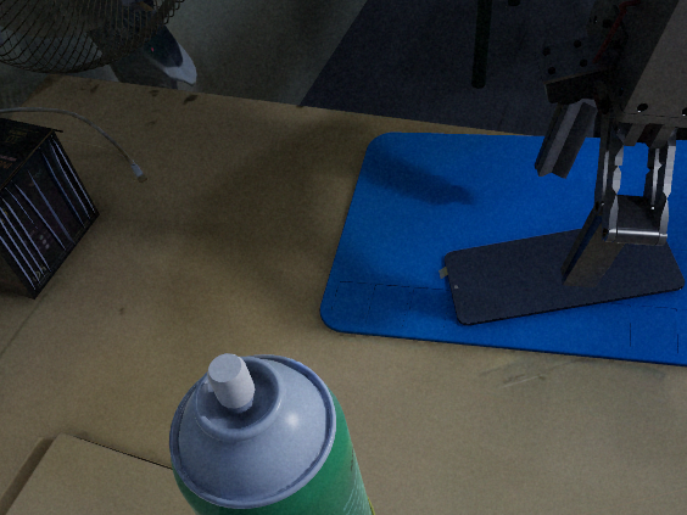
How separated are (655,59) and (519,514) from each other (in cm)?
25.7

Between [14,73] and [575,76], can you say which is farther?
[14,73]

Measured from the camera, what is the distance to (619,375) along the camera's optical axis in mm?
524

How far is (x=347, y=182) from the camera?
26.49 inches

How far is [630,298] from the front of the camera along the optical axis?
55.4 centimetres

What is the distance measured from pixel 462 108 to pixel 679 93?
146.0 centimetres

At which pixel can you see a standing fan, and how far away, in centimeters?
(134, 61), 102.8 centimeters

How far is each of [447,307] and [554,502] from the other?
5.91 inches

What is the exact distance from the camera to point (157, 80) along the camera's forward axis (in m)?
1.062

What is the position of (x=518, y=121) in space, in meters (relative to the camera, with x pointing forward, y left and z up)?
(1.789, -0.370, 0.289)

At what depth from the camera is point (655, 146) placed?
0.435 m

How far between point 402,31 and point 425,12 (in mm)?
86

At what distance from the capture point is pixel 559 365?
53.5 centimetres

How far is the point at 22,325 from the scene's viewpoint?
0.631 meters

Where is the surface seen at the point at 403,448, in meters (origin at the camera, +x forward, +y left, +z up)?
(0.515, -0.037, -0.118)

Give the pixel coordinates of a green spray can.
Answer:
(245, 423)

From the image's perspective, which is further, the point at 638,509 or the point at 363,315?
the point at 363,315

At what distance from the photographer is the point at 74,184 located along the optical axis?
66.0cm

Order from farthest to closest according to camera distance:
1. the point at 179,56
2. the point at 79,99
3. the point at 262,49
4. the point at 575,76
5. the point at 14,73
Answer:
1. the point at 262,49
2. the point at 14,73
3. the point at 179,56
4. the point at 79,99
5. the point at 575,76
